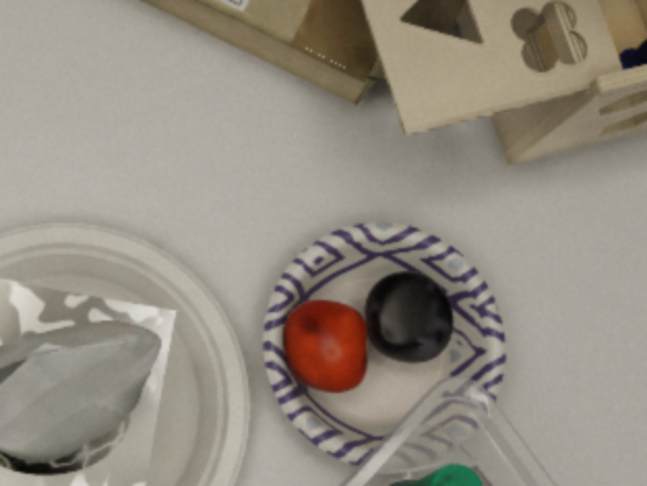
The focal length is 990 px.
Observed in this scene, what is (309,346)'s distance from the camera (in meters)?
0.58

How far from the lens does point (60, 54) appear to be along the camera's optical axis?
0.65 m

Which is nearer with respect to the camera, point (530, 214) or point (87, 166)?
point (87, 166)

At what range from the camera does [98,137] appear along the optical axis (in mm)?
638

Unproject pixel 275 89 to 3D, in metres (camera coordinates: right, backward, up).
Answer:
(-0.032, -0.667, 0.104)

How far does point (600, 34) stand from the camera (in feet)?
1.87

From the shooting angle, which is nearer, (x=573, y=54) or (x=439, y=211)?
(x=573, y=54)

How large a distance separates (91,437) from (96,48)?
29.1 cm

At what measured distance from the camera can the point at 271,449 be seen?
617 millimetres

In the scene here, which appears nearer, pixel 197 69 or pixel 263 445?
pixel 263 445

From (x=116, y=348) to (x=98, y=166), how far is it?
0.809 ft

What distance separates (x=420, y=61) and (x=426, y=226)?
0.492ft

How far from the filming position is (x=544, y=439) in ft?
2.13

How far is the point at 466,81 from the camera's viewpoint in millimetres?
549

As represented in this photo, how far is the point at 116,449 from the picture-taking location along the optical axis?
0.47 m

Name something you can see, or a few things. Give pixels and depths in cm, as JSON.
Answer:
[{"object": "tissue", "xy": [94, 389], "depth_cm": 43.3}]

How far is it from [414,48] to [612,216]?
22.5cm

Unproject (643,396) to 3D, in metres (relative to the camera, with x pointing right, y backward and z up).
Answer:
(0.211, -0.669, -0.101)
